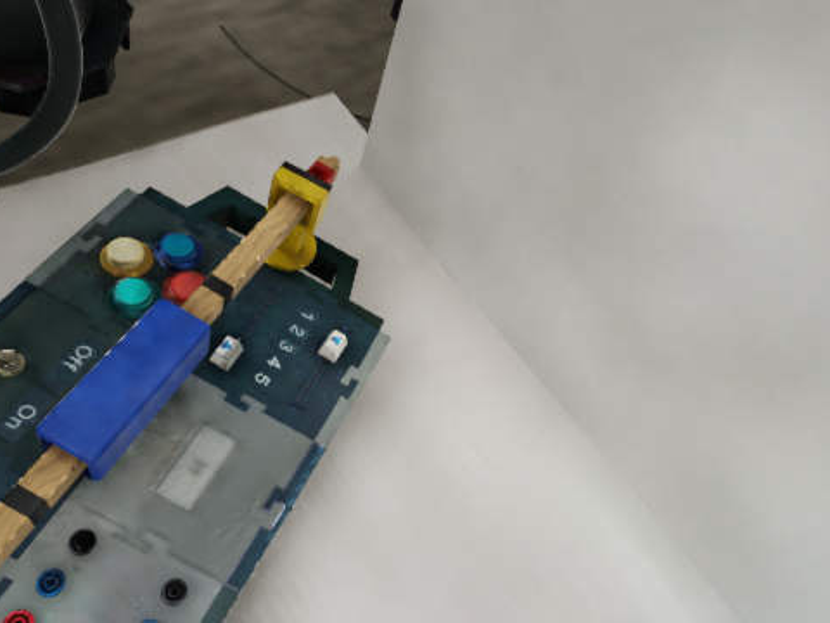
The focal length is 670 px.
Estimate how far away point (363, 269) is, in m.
0.642
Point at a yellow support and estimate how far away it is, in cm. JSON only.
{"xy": [305, 251], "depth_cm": 51.3}
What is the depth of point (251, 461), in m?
0.426
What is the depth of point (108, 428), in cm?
33.6
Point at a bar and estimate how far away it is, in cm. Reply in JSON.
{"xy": [11, 530], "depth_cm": 30.8}
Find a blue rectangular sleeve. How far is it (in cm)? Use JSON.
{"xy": [154, 350], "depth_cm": 36.5}
